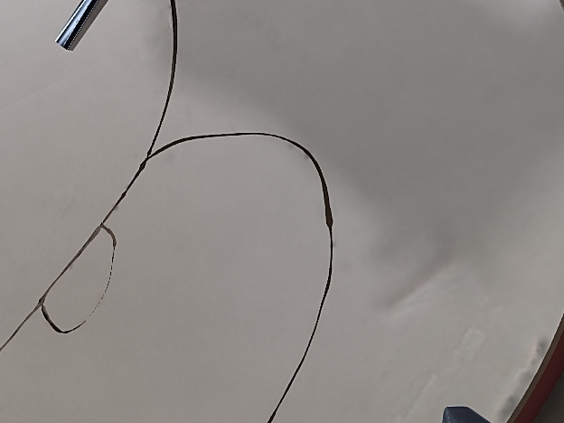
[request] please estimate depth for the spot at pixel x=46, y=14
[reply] 39.9 cm
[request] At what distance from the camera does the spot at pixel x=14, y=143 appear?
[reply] 39.0 cm
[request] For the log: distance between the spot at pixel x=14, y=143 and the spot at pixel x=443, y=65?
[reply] 20.8 cm
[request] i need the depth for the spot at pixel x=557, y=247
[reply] 25.1 cm
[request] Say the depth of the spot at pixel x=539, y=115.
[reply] 26.3 cm
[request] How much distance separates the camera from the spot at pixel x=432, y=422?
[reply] 25.8 cm
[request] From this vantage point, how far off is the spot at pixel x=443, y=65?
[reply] 28.3 cm
